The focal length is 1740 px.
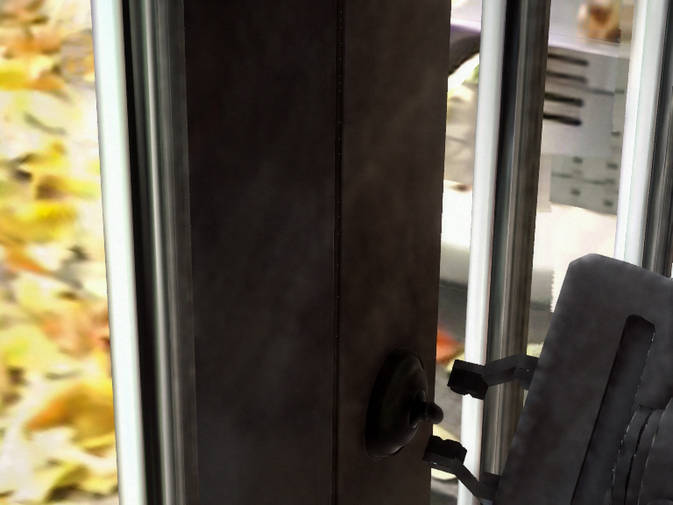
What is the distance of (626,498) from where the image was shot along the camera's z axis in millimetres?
854

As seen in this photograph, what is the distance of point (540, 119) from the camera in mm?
1067

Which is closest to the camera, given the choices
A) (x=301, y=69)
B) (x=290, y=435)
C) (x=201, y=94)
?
(x=201, y=94)

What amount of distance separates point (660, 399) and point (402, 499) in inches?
7.33

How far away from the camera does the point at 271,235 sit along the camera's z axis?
0.77 m

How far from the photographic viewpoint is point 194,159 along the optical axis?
2.262 ft

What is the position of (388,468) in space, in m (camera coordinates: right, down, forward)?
(0.029, 0.119, 0.958)

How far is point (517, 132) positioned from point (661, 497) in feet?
0.99

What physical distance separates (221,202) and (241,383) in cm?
9.5

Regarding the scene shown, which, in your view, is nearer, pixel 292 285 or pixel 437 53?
pixel 292 285

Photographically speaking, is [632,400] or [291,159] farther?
[632,400]

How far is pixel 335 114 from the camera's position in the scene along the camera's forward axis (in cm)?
80.2

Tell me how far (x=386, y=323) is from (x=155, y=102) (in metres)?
0.28

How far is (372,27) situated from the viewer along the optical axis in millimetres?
810

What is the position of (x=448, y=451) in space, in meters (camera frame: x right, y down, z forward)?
(0.058, 0.103, 0.903)

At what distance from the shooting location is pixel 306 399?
83.7 centimetres

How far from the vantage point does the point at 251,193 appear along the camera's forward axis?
2.425 feet

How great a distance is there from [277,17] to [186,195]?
0.09 m

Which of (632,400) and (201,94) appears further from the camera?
(632,400)

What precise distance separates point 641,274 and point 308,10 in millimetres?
251

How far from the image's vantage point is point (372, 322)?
0.89 m

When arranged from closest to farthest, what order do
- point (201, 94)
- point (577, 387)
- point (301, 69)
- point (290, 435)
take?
point (201, 94) < point (301, 69) < point (290, 435) < point (577, 387)

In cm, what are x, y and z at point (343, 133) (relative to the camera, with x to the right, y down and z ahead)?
(0.3, -5.5, 80.6)
